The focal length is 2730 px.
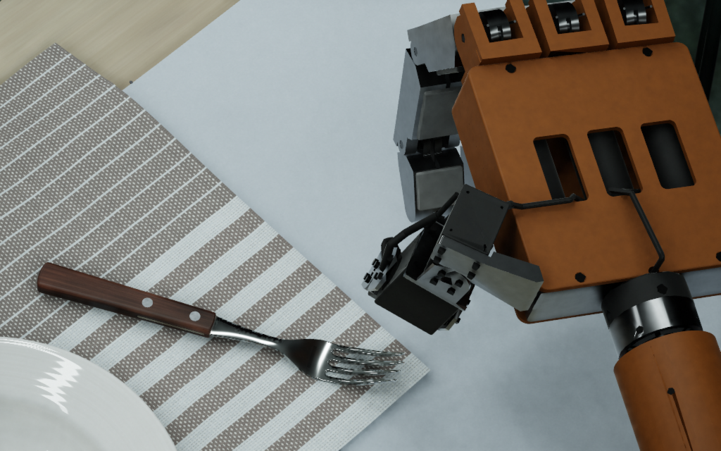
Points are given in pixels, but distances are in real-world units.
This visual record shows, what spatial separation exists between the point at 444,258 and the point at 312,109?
313mm

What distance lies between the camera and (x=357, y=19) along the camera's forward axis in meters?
1.589

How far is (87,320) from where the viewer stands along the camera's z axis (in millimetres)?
1471

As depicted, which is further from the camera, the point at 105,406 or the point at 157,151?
the point at 157,151

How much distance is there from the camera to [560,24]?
133.6 cm

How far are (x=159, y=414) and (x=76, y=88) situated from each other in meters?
0.214

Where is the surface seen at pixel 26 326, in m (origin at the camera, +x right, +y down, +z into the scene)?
(-0.179, 0.054, 1.467)

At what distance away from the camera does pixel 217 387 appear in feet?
4.780

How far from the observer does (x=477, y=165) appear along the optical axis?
1316mm

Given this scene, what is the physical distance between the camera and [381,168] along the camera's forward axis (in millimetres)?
1538

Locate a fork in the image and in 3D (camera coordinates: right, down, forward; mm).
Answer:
(318,355), at (-23, 70, 1469)

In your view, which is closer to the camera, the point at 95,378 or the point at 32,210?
the point at 95,378

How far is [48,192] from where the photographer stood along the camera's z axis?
1511mm

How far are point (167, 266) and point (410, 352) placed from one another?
0.141 m

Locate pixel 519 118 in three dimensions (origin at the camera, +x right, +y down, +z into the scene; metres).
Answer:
(0.076, -0.051, 1.306)

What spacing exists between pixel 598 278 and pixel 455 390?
0.217 m

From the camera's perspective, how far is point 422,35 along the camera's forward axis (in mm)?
1385
